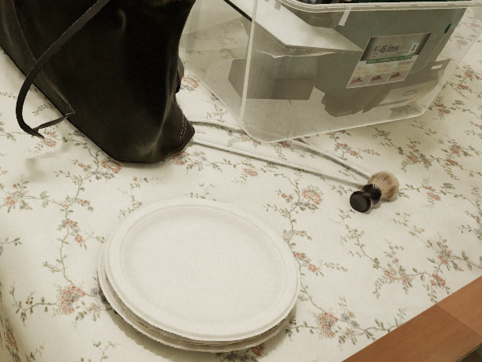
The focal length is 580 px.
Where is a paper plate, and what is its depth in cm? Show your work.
Location: (233, 278)
Edges: (108, 239), (296, 299)
Size in the image = √((296 - 108)² + (299 - 239)²) = 197 px
True size ≈ 25.2 cm
Depth = focal length · true size / size in the image = 580 · 25.2 / 197 = 74.2 cm
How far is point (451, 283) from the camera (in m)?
0.893
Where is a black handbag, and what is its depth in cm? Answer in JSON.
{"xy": [106, 89], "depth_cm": 83.0}
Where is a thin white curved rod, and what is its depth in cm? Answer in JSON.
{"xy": [247, 154], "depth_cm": 100.1}
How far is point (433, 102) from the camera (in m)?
1.283
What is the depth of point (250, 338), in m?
0.683
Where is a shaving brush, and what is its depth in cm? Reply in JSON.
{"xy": [377, 182], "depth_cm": 97.9}
